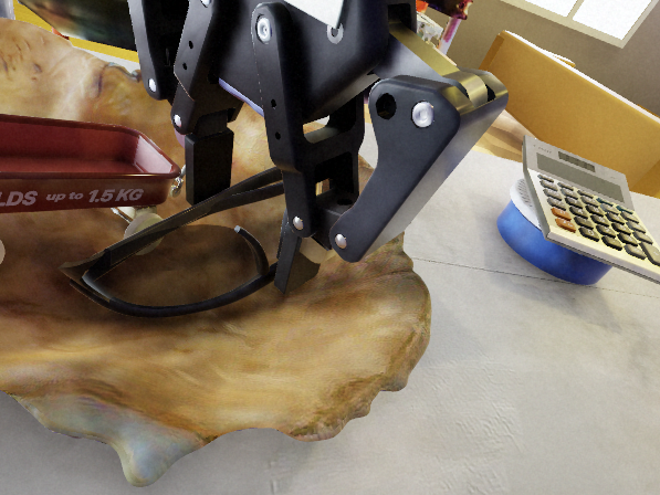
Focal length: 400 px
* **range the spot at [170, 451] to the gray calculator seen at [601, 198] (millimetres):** 376
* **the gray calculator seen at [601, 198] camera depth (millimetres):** 350
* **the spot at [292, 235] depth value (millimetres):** 147
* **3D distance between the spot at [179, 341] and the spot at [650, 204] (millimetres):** 640
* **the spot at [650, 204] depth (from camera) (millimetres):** 565
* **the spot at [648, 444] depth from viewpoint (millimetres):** 222
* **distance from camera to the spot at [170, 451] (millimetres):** 95
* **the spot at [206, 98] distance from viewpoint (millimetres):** 151
